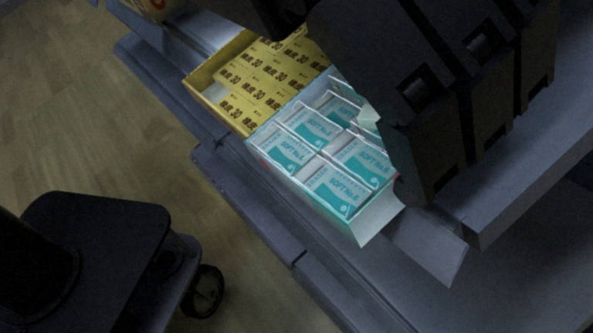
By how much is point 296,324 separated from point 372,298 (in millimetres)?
663

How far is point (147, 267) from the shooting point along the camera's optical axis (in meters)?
1.051

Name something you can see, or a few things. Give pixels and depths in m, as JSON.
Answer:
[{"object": "packed teal eraser", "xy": [303, 121], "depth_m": 0.339}, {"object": "teal tray", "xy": [369, 214], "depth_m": 0.275}, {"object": "packed yellow eraser", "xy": [294, 52], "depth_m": 0.415}]

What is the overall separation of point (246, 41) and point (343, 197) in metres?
0.226

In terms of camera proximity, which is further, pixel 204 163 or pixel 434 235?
pixel 204 163

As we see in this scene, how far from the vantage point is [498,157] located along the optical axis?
292mm

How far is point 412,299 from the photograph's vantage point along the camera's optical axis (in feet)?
2.123

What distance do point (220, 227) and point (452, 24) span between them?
147.0 cm

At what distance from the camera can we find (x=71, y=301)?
1.065 m

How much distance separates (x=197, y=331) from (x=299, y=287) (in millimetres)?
324

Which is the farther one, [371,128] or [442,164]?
[371,128]

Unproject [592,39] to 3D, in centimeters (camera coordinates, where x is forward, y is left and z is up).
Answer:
(32.2, -19.8, 8.5)

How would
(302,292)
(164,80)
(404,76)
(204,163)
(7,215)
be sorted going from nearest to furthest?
(404,76) < (7,215) < (164,80) < (302,292) < (204,163)

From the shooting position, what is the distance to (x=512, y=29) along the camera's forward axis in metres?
0.197

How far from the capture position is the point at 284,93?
1.261 feet

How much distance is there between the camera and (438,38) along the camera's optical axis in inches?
7.55

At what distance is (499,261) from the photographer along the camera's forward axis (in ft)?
2.086

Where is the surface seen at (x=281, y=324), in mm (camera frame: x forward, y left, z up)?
(1301, 41, -428)
